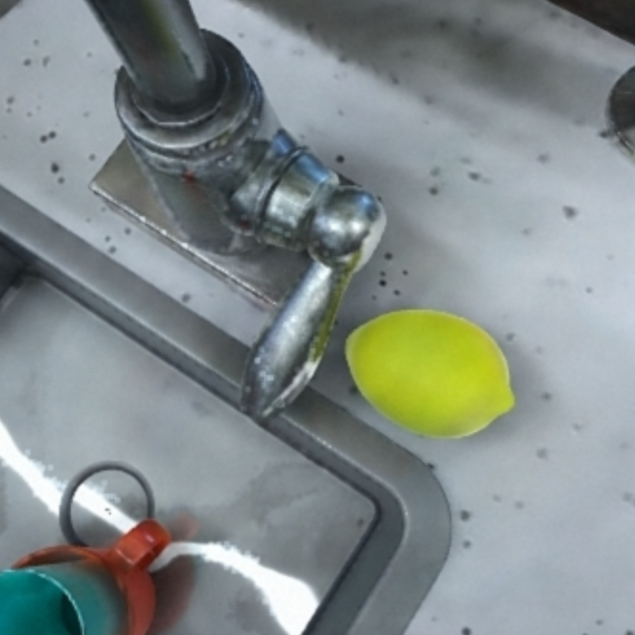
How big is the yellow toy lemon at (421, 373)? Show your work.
Physical span ≈ 4.8 cm
Endpoints: (352, 373), (508, 373)
Span in pixels = 508 - 352 = 156 px
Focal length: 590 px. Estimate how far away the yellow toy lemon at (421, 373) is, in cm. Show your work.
Distance = focal length · physical span / span in pixels = 590 · 4.8 / 156 = 18.2 cm
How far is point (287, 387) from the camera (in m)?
0.176
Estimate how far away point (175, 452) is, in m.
0.272
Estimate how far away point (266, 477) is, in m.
0.269
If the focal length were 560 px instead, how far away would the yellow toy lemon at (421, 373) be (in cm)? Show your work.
Distance = focal length · physical span / span in pixels = 560 · 4.8 / 156 = 17.2 cm
